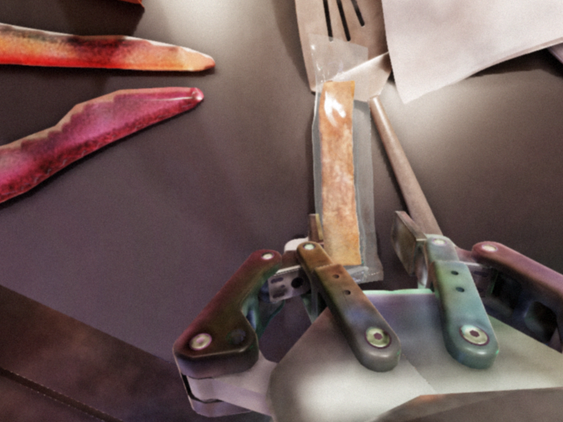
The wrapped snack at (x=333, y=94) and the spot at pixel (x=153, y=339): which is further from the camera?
The spot at pixel (x=153, y=339)
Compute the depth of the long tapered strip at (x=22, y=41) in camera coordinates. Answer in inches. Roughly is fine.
Approx. 8 inches
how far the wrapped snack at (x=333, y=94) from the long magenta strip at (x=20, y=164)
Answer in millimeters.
Approx. 202 millimeters
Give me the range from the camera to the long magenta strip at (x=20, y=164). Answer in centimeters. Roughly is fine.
Approx. 19 centimeters
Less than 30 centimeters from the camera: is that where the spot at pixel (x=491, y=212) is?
Yes
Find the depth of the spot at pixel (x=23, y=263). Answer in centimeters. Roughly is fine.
Approx. 20 centimeters
